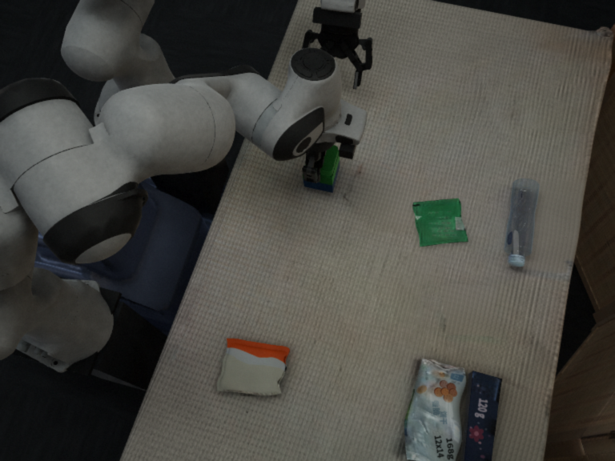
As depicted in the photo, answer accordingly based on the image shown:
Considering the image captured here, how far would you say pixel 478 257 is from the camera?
125.9 cm

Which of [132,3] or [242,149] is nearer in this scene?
[132,3]

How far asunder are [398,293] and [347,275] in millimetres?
106

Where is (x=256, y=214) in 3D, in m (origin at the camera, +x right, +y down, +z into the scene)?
(-0.107, -0.033, 1.315)

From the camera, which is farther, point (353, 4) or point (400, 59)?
point (400, 59)

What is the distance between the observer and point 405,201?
1.31 m

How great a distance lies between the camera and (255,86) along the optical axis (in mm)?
983

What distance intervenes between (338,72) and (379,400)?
1.980 feet

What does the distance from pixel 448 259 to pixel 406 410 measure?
31.0cm

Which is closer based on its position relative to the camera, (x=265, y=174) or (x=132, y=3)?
(x=132, y=3)

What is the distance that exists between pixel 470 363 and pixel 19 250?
823 mm

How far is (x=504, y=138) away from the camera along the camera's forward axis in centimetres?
135.2

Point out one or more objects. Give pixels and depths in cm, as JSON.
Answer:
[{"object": "green flat packet", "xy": [443, 222], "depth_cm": 128.4}, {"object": "white snack bag", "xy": [432, 408], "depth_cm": 112.7}, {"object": "clear plastic bottle", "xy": [519, 211], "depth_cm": 123.8}, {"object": "dark blue long box", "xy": [477, 409], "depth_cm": 111.7}]

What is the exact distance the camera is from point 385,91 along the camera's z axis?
1409 mm

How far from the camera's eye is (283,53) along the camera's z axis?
4.791 ft

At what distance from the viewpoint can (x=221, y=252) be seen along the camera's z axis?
1.29m

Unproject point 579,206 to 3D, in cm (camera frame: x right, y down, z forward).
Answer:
(56.1, -5.0, 128.8)

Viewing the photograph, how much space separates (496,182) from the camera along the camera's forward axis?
131.5cm
